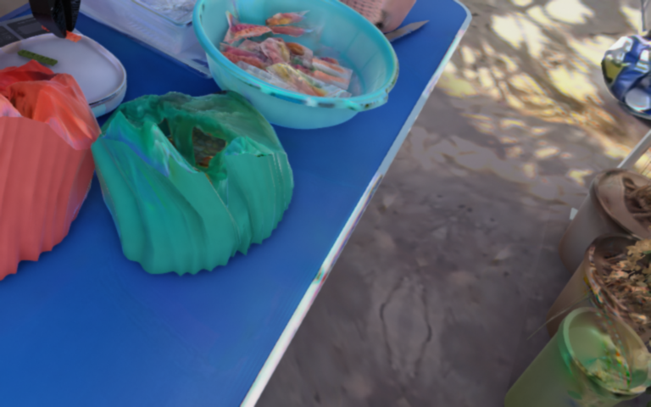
distance camera the clear tray located at (198, 67)
Round it. Reply in plain English.
Answer: The camera sees the clear tray located at (198, 67) at a depth of 39 inches.
How far into the scene is point (345, 224), counting from the camera? Round it. Reply in plain English.
Answer: The camera is separated from point (345, 224) by 34 inches.
How far is point (109, 168) from me, looking through this camera? Round it. Reply in plain English.
Answer: From the lens, point (109, 168) is about 27 inches away.
